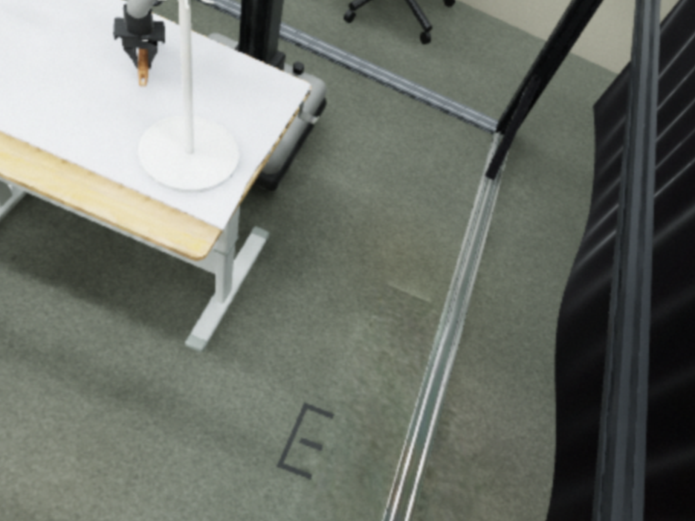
(1) Estimate the camera's range to the white utensil stand near 173,150. Tell me briefly.
Solution: That's 125 centimeters.
(2) what's the real distance the white utensil stand near 173,150 to the spot at pixel 300,222
Tell me briefly.
Solution: About 76 centimeters.
(3) Tell which is farther away: the spot at pixel 213,17 or the spot at pixel 300,222. Tell me briefly.
Solution: The spot at pixel 213,17 is further away.
(4) Tell me the distance from the camera to the spot at pixel 239,275. Tell me briefly.
Solution: Around 178 centimeters.
